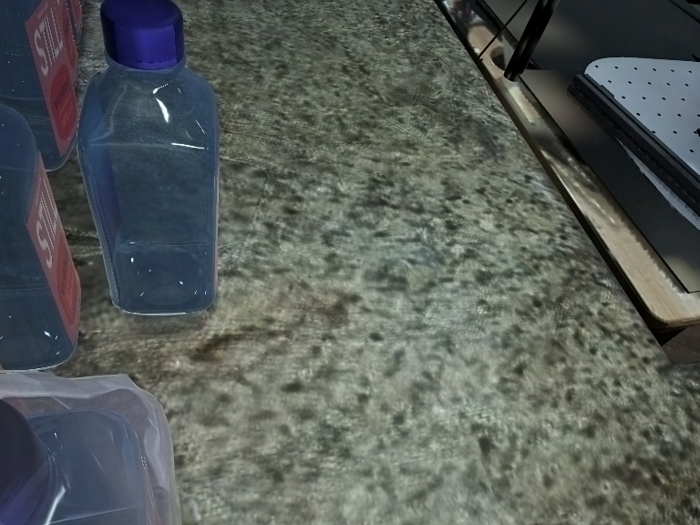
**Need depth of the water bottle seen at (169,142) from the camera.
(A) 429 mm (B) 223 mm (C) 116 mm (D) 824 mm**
B

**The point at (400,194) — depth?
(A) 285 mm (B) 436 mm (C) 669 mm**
B

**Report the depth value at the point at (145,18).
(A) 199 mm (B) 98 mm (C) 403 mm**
A

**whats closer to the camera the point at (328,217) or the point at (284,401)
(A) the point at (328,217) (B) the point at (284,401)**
B

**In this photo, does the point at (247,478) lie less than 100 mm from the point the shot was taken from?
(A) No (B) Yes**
A

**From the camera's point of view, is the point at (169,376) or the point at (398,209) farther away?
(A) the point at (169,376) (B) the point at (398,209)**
B

